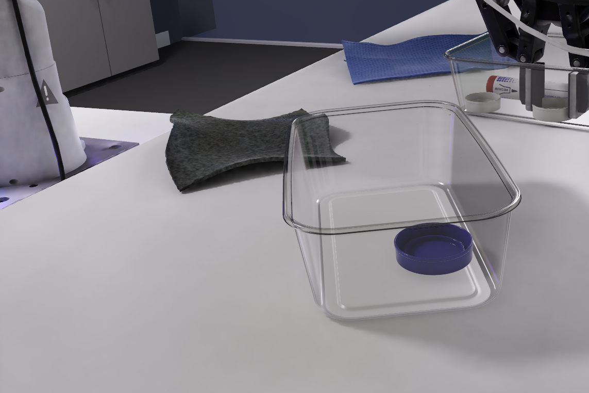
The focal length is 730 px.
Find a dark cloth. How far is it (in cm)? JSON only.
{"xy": [190, 140], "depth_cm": 55.5}
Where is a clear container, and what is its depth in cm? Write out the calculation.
Location: (393, 234)
Endpoints: (284, 220), (521, 196)
Size in pixels = √((521 - 284)² + (220 - 196)²) = 238 px
True size ≈ 10.7 cm
Depth = focal length · true size / size in pixels = 730 · 10.7 / 238 = 32.8 cm
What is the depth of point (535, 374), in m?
0.295
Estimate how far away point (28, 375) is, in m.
0.325
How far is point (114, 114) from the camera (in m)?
1.275
